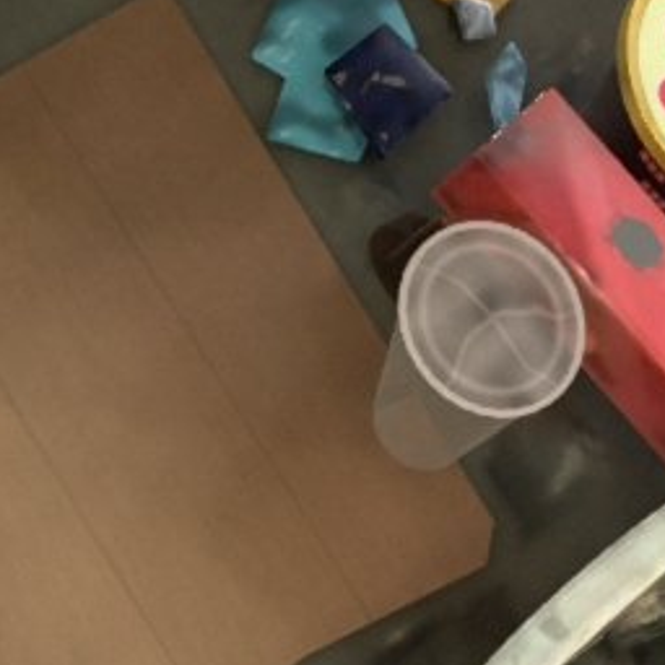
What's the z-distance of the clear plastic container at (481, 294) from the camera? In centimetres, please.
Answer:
98.2
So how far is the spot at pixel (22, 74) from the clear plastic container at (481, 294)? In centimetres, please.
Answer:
30.4
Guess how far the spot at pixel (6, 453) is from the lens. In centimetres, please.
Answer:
104.6
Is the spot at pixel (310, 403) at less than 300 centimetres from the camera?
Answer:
yes
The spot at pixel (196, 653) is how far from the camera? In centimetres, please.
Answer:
105.2
